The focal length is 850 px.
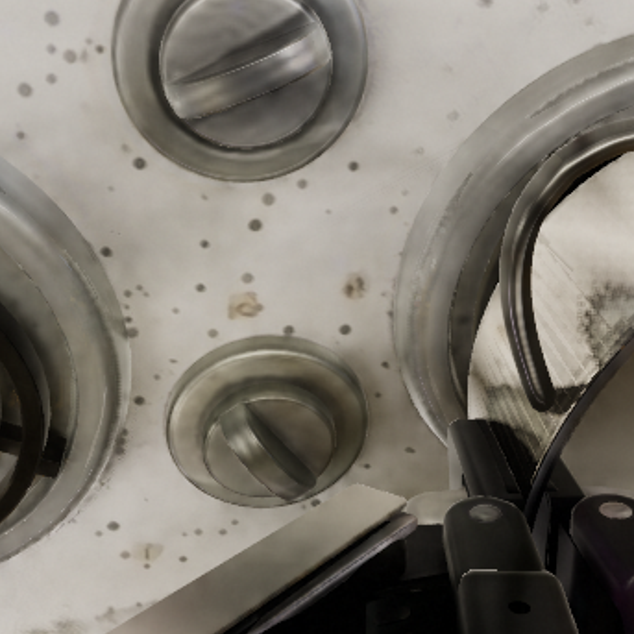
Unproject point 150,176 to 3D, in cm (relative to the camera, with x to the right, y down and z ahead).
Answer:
(-3.7, -3.2, 19.1)

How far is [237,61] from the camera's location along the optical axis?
162mm

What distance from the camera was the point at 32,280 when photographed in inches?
7.38

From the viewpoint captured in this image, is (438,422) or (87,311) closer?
(87,311)

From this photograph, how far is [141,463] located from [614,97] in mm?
149

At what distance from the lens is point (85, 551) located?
242 millimetres

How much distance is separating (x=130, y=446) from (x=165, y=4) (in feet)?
0.38

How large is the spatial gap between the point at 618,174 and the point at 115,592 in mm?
183

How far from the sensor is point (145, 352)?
213 mm

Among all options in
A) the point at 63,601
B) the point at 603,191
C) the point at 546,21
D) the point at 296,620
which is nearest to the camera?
the point at 296,620

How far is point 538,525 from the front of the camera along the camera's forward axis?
13.7 centimetres

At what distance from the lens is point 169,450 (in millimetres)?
224

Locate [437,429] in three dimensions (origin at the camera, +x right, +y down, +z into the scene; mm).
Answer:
(32, 30, 223)

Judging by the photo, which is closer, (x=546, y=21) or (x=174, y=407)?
(x=546, y=21)

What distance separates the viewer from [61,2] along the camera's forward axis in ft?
0.56

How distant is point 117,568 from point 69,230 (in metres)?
0.11

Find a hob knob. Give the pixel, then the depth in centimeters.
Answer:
(254,91), 16.2 centimeters

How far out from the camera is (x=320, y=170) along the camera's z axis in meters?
0.19
